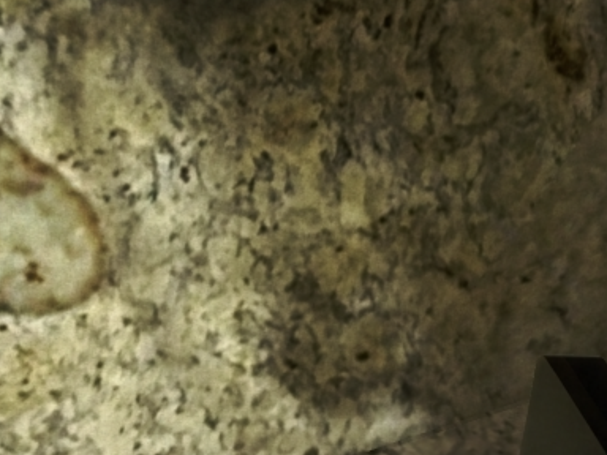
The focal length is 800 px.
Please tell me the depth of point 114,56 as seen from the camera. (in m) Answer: I'd say 0.299 m.
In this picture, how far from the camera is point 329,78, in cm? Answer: Depth: 32.5 cm.
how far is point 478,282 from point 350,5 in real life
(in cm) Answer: approx 14.5 cm
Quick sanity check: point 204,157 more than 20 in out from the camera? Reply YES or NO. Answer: NO
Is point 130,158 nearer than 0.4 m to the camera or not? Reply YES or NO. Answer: YES
